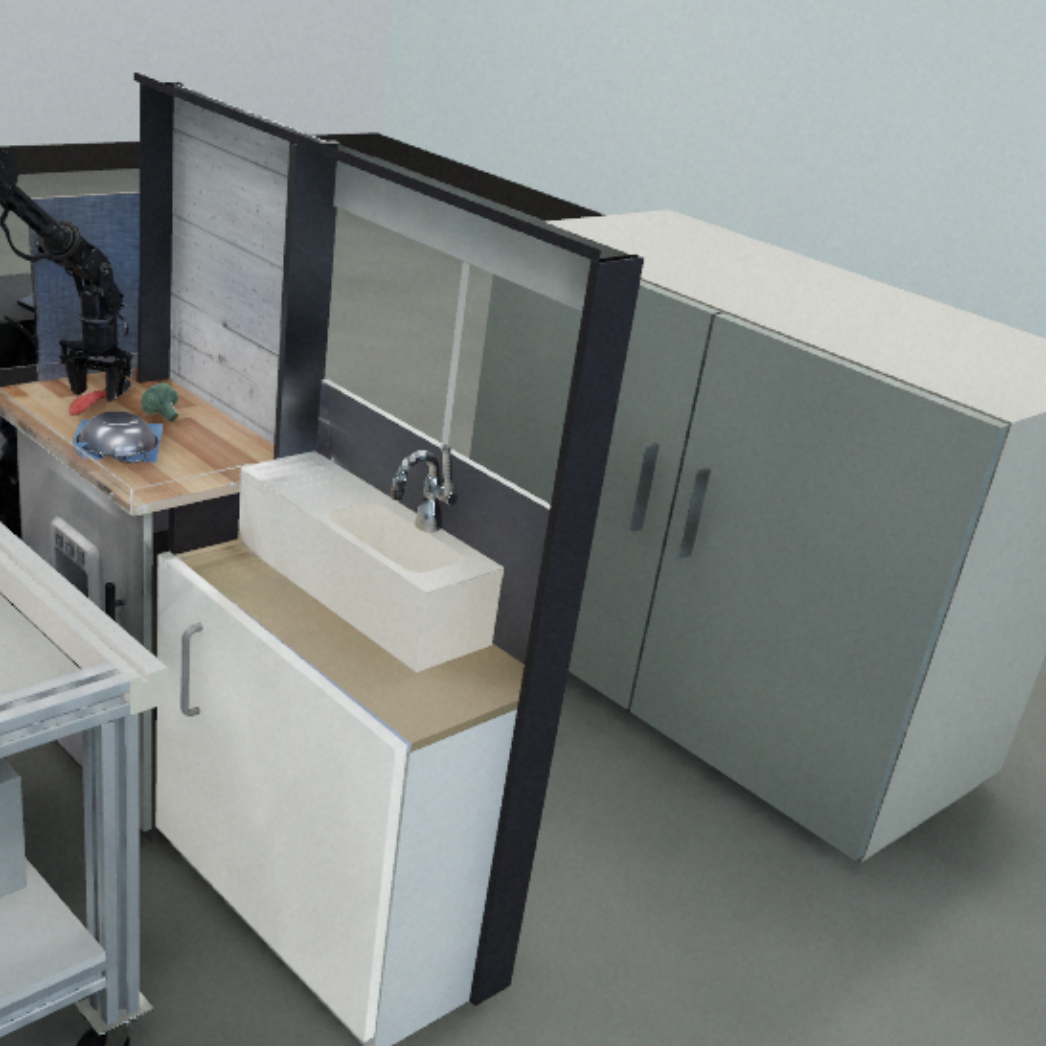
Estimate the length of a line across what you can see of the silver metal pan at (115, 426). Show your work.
Real size ≈ 8.6 cm
Opposite edges: (86, 425), (156, 446)
Apparent size = √((156 − 86)² + (446 − 425)²) = 73 px
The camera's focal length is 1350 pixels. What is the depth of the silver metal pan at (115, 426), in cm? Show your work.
Depth = focal length × real size / apparent size = 1350 × 8.6 / 73 = 159.0 cm
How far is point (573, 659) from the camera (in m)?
2.243
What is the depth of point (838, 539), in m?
1.793
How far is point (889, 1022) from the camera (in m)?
1.703
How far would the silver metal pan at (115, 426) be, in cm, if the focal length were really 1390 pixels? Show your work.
Depth = focal length × real size / apparent size = 1390 × 8.6 / 73 = 163.8 cm
